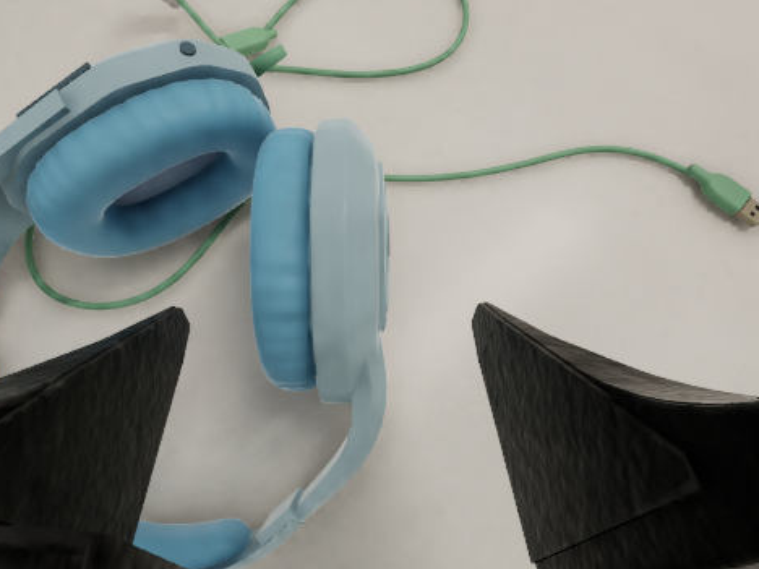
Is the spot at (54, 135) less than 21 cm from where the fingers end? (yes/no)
Yes

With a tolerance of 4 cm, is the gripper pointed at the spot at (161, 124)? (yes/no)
No

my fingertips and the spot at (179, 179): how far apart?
My estimate: 11.9 cm.

